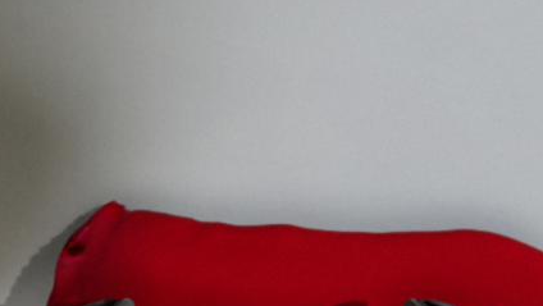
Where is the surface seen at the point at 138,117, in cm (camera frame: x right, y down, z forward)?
(-2.9, -0.8, 13.6)

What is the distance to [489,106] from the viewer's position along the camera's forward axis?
0.136 meters

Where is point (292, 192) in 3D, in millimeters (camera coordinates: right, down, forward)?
(5, 10, 149)

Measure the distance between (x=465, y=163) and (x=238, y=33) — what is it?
0.061 meters

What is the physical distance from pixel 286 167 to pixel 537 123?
0.057 meters

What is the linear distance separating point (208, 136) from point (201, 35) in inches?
0.96

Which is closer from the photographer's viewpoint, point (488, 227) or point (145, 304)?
point (145, 304)

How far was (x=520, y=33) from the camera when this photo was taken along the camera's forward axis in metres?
0.127

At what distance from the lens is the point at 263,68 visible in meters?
0.130

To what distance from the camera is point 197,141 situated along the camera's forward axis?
140mm

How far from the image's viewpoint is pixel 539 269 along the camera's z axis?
0.146 meters

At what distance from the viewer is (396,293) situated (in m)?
0.137

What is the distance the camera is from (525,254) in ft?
0.478

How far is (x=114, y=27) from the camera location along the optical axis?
0.124 meters

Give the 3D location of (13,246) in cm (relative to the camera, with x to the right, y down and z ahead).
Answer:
(-6.6, 2.4, 15.6)

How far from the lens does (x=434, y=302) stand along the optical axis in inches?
4.66

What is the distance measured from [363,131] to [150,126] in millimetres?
48

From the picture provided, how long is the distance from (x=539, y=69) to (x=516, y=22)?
1.3 cm

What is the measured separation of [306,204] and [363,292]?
2.7 centimetres
